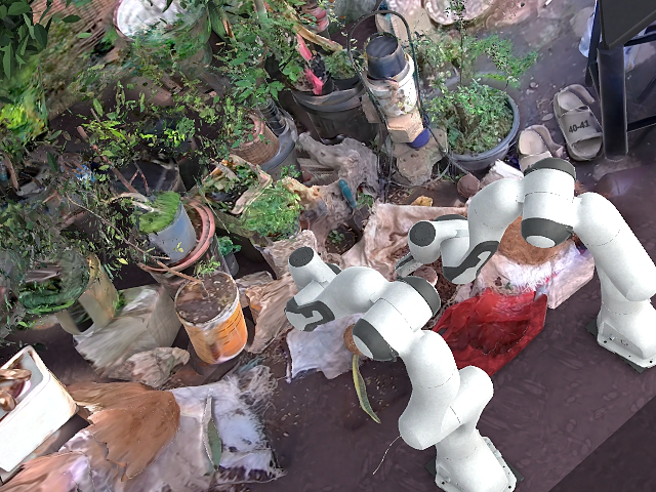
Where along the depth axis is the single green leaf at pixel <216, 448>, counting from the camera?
2.96 m.

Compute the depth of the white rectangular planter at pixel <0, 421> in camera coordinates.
2.95 m.

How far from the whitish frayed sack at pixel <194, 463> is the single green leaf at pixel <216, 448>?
0.08 m.

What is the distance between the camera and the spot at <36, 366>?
3.04 m.

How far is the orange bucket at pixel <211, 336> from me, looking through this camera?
3.01 m.

